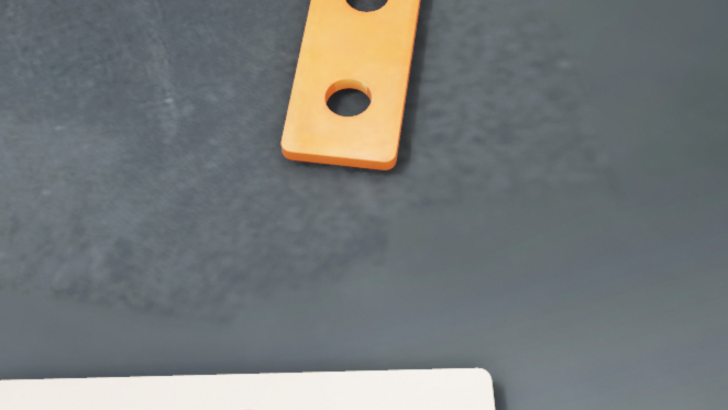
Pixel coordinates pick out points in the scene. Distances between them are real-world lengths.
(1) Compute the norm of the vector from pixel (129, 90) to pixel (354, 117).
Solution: 6.3 cm
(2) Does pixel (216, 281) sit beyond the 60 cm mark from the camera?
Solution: no
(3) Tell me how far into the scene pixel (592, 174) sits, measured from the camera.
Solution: 32.0 cm
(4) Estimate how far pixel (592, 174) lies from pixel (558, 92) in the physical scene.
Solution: 2.7 cm
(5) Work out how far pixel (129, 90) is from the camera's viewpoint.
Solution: 33.6 cm
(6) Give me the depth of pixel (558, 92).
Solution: 33.3 cm
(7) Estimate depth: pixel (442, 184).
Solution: 31.9 cm
